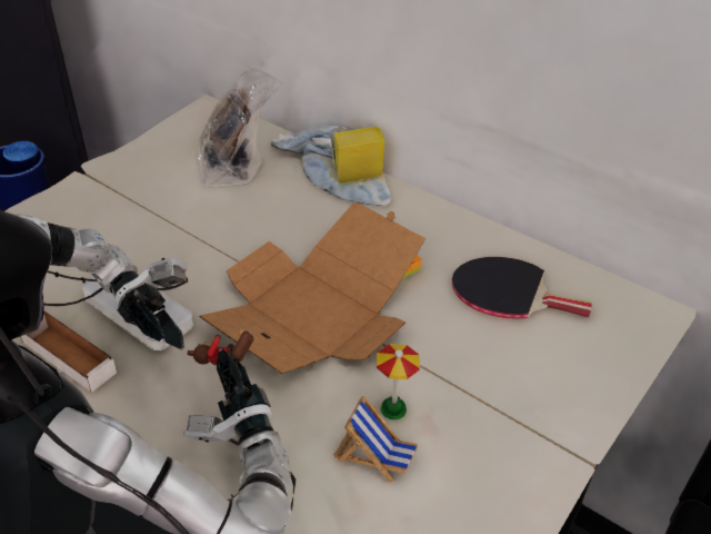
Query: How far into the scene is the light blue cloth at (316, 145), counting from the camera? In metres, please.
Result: 1.68
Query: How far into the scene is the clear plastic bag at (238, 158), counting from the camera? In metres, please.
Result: 1.59
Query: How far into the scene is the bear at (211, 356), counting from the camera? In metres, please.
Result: 1.12
